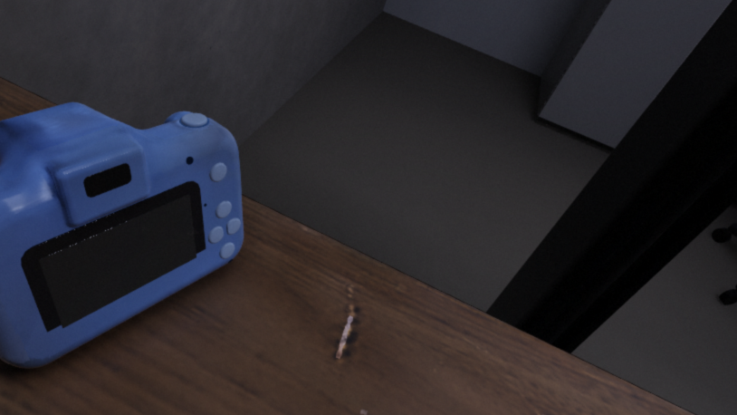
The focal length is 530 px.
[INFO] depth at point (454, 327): 203 mm
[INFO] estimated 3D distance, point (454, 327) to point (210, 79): 1160 mm
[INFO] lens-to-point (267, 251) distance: 201 mm
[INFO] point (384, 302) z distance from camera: 201 mm
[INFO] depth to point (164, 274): 159 mm
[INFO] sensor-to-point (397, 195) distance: 1681 mm
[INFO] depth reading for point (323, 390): 166 mm
